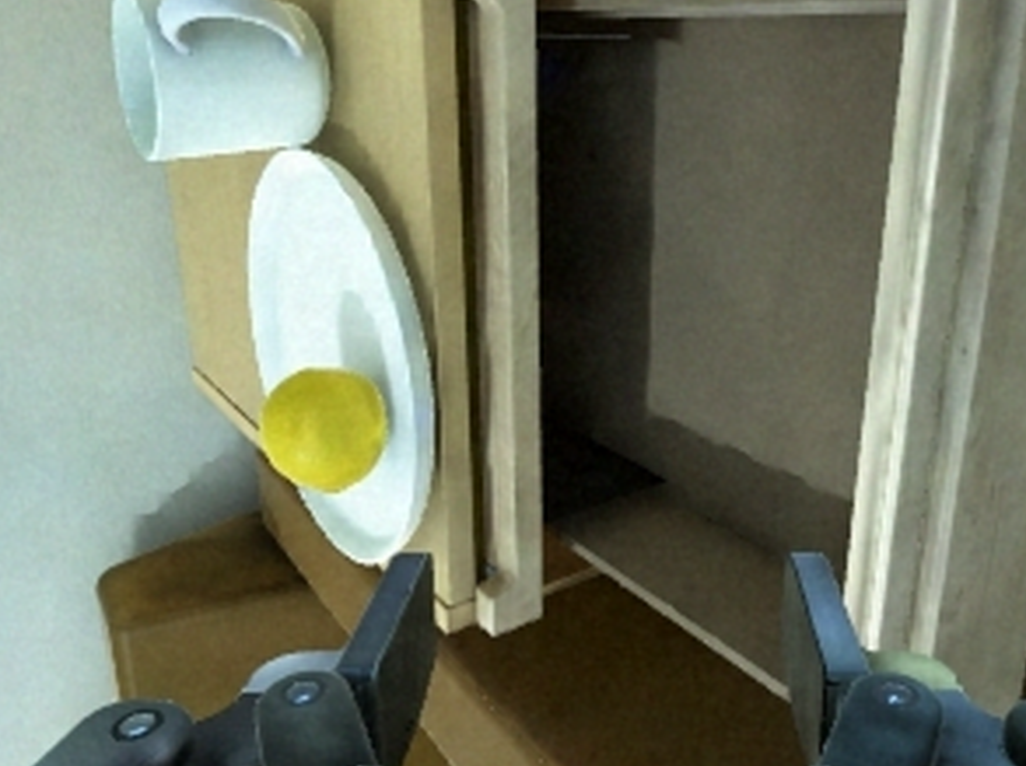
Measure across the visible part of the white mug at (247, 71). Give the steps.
Real size ≈ 12.6 cm
Edge pixels: (116, 71), (328, 71)
Size in pixels = 328 - 116 = 212 px
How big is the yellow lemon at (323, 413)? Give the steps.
Real size ≈ 7.2 cm
Edge pixels: (323, 368), (323, 493)
Size in pixels = 493 - 368 = 125 px
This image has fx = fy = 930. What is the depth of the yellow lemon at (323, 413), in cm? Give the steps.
Depth = focal length · real size / size in pixels = 930 · 7.2 / 125 = 53.6 cm
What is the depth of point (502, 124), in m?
0.47
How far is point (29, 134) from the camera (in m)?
0.86
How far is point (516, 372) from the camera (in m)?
0.51
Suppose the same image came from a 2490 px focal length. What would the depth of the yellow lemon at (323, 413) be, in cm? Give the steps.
Depth = focal length · real size / size in pixels = 2490 · 7.2 / 125 = 143.4 cm
